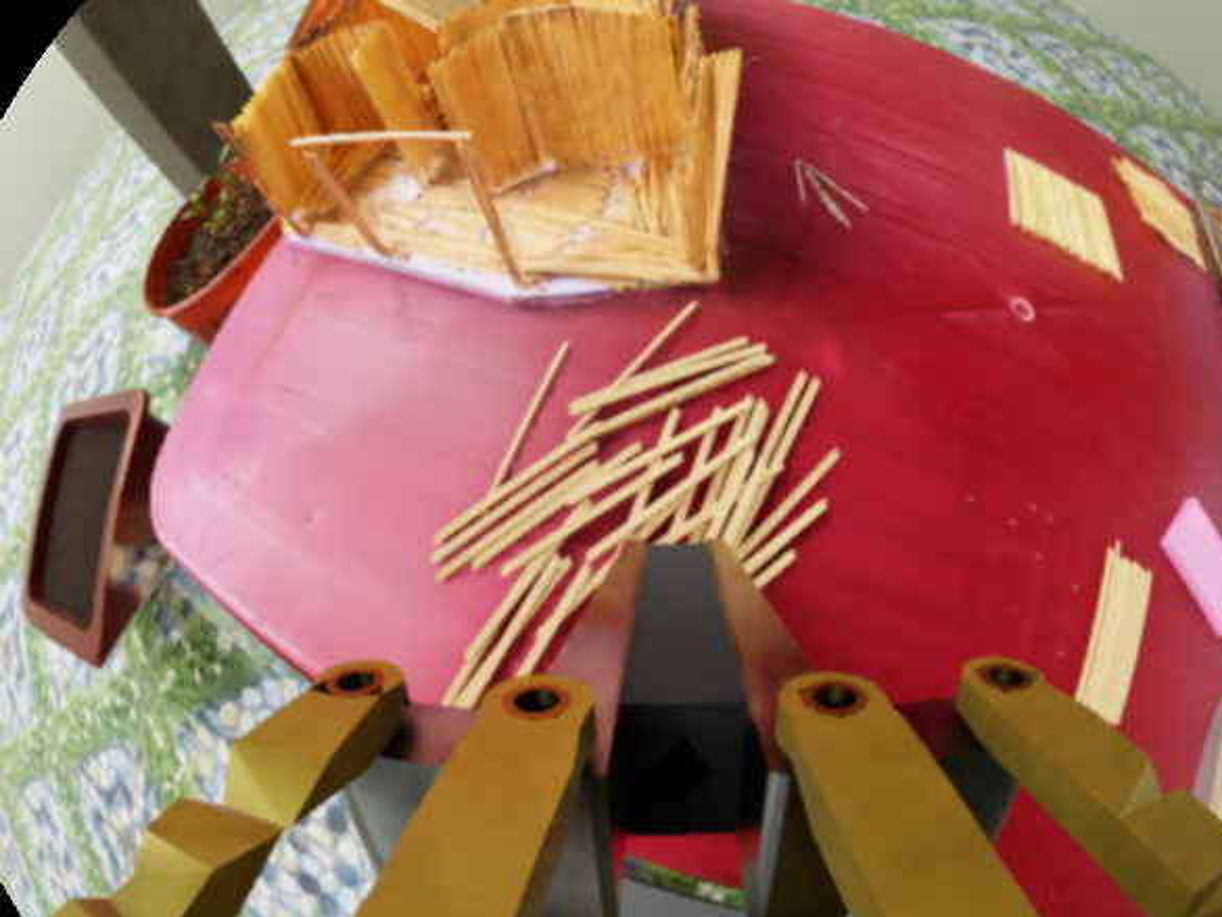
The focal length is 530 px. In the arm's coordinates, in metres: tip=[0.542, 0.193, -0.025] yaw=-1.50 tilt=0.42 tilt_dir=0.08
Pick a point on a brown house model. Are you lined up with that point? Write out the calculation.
Brown house model: pixel (558, 172)
Spot straight below the gripper: (674, 595)
Gap right in the image ≈ -0.042 m
Gap up in the image ≈ 0.151 m
Image right, in the arm's axes = (cos(yaw), sin(yaw)) = (cos(-1.50), sin(-1.50)) = (0.071, -0.997)
Image up, in the arm's axes = (-sin(yaw), cos(yaw)) = (0.997, 0.071)
Move = gap right × image right + gap up × image up = -0.042 × (0.071, -0.997) + 0.151 × (0.997, 0.071) = (0.148, 0.053) m
Goal = tip + move = (0.542, 0.193) + (0.148, 0.053) = (0.690, 0.246) m
Distance to move = √(0.148² + 0.053²) = 0.157 m
Lined up (within 0.02 m)? 0.157 ≥ 0.02, so no
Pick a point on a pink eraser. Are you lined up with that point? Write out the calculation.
Pink eraser: pixel (1218, 583)
Spot straight below the gripper: (674, 595)
Gap right in the image ≈ 0.220 m
Gap up in the image ≈ -0.012 m, ignoring height (the point only appears above the landing spot because of the viewpoint)
Image right, in the arm's axes = (cos(yaw), sin(yaw)) = (cos(-1.50), sin(-1.50)) = (0.071, -0.997)
Image up, in the arm's axes = (-sin(yaw), cos(yaw)) = (0.997, 0.071)
Move = gap right × image right + gap up × image up = 0.220 × (0.071, -0.997) + (-0.012) × (0.997, 0.071) = (0.004, -0.220) m
Goal = tip + move = (0.542, 0.193) + (0.004, -0.220) = (0.546, -0.027) m
Distance to move = √(0.004² + (-0.220)²) = 0.220 m
Lined up (within 0.02 m)? 0.220 ≥ 0.02, so no
